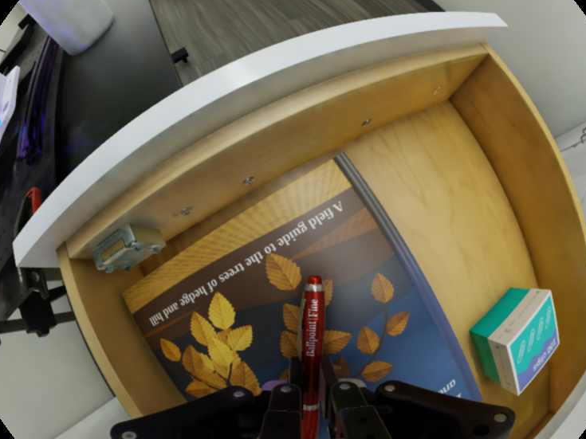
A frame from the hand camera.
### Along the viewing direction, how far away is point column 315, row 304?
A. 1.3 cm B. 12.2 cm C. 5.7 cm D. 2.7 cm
B.

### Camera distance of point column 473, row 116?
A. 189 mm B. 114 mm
A.

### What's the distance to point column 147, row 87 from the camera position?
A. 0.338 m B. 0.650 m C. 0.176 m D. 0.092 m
C.

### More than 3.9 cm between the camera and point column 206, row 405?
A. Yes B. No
A.

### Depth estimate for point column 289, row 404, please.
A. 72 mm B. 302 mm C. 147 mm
A.

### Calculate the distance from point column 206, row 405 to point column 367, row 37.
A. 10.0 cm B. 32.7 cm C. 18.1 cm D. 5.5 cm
C.

